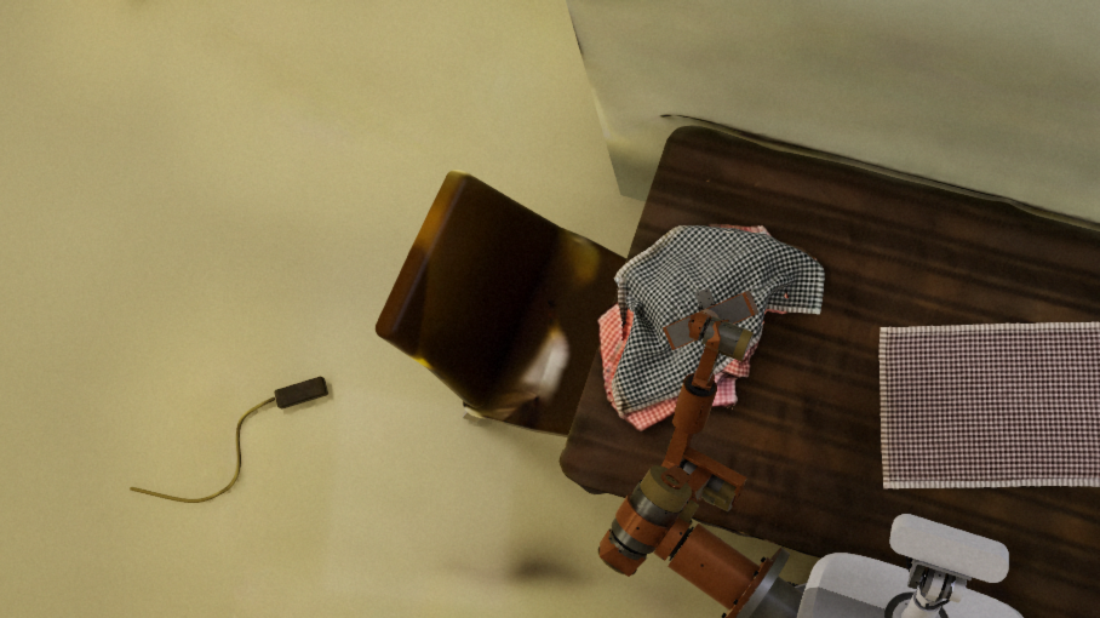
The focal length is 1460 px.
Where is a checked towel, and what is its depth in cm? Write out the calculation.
Pixel: (944, 434)
Opposite edges: (989, 324), (990, 487)
Span in the image = sqrt((990 - 989)**2 + (487 - 324)**2) = 163 px
Real span ~ 30.0 cm
Distance = focal length * real span / span in the image = 1460 * 30.0 / 163 = 268.7 cm
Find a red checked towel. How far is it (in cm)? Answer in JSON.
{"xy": [616, 344], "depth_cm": 278.8}
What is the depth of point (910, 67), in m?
2.326
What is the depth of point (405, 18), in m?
3.802
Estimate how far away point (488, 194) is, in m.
2.893
